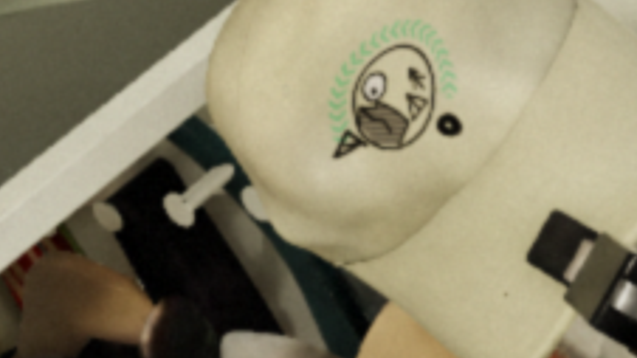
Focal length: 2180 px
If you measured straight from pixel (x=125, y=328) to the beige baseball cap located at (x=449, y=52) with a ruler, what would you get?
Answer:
0.494 metres.
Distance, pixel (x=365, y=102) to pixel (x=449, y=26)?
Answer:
0.043 metres.
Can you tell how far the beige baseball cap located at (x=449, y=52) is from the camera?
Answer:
0.815 metres.
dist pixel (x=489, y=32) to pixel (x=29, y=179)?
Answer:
0.227 metres.
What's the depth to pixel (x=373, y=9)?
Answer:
0.821 metres.
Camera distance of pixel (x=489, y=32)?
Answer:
0.819 metres.
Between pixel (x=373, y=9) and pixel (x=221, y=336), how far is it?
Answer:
0.497 metres.
